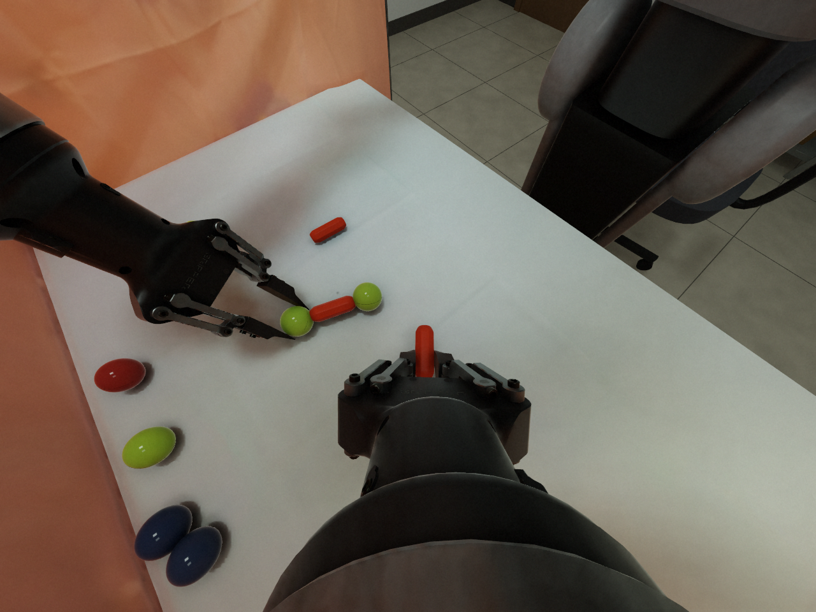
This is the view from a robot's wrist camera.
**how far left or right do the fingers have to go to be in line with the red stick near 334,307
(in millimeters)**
100 millimeters to the left.

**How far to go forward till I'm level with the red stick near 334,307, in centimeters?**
~3.6 centimeters.

